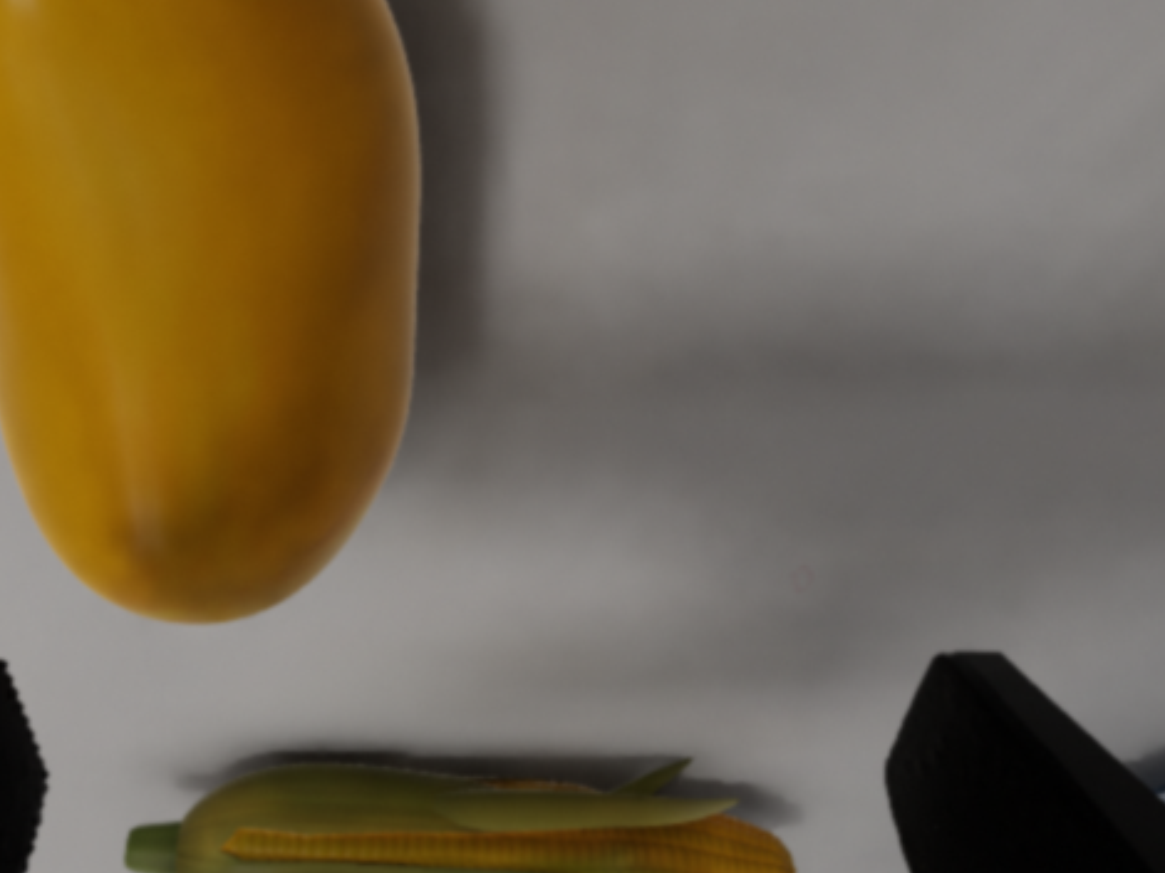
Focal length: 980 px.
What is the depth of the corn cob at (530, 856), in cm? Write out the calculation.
Physical span ≈ 19.8 cm
Edge pixels: (123, 864), (790, 852)
Span in the image = √((790 - 123)² + (864 - 852)²) = 667 px
Distance from the camera = focal length · physical span / span in the image = 980 · 19.8 / 667 = 29.1 cm
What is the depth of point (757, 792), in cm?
31.7
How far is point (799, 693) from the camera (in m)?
0.271
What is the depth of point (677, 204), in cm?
15.8
